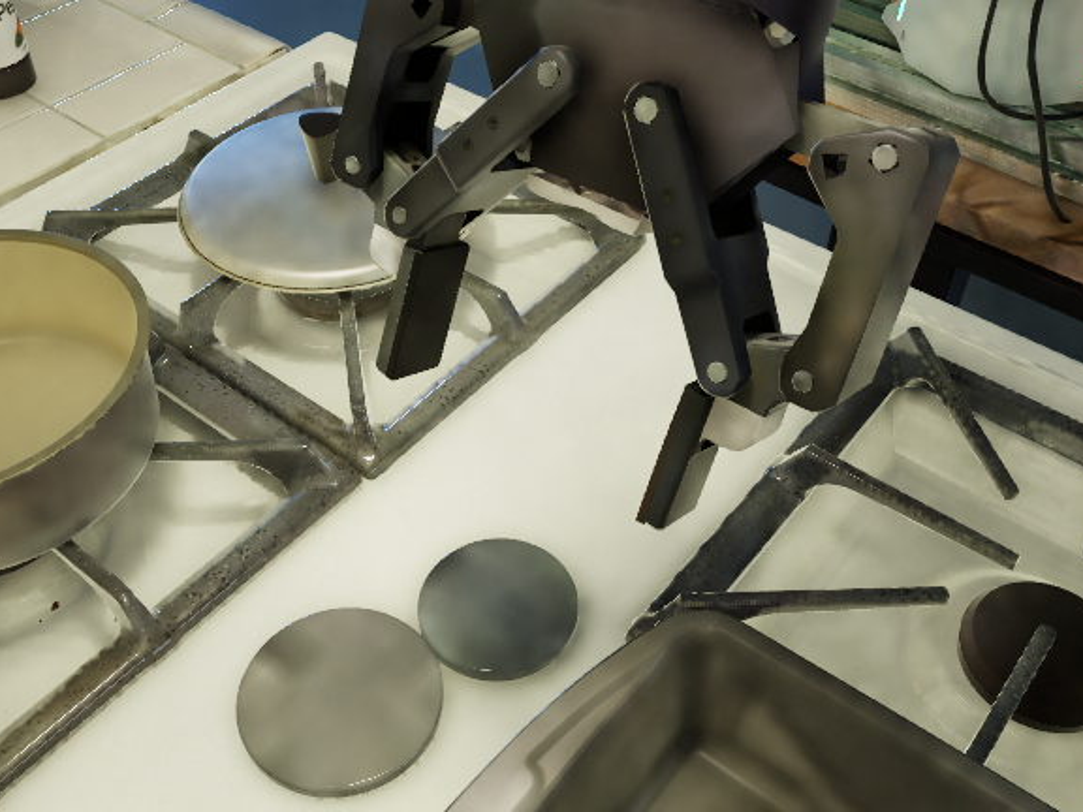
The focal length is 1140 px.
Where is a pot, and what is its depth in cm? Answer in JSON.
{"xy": [49, 311], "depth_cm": 53.6}
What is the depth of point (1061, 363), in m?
0.569
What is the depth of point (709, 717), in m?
0.394
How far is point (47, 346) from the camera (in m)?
0.542
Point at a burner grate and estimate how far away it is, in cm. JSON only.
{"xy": [907, 361], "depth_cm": 55.5}
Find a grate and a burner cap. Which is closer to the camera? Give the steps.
Grate: pixel (322, 482), depth ≈ 50.9 cm
Burner cap: pixel (333, 718), depth ≈ 43.2 cm
Depths: 43.2 < 50.9
Closer: burner cap
